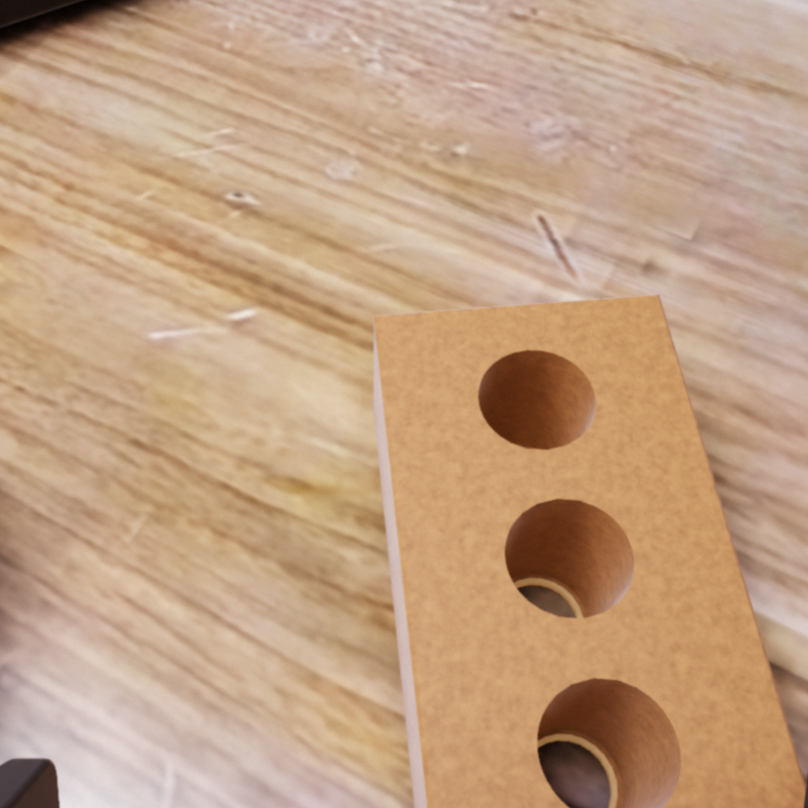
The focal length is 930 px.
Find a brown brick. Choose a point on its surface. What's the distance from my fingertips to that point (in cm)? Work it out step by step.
Where the fingertips would meet: at (431, 806), depth ≈ 9.4 cm
Brown brick: at (611, 452), depth ≈ 15.2 cm
Ahead = object depth - fingertip depth = 15.2 - 9.4 = 5.8 cm
Right of the fingertips ≈ 3.4 cm
Down from the fingertips ≈ -3.5 cm
Distance = sqrt(ahead^2 + right^2 + down^2) = sqrt(5.8^2 + 3.4^2 + (-3.5)^2) = 7.6 cm
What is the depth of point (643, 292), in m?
0.211
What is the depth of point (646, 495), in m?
0.148
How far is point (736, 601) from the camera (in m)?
0.139
